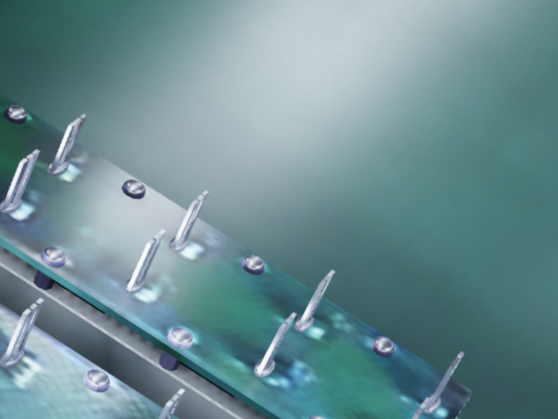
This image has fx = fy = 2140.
The distance between the lens and point (83, 296) is 42.3 cm.
Point (63, 404) sits 39.2 cm from the camera.
Taking point (45, 298) as the reference, point (543, 66) is farther away by 20.9 cm.
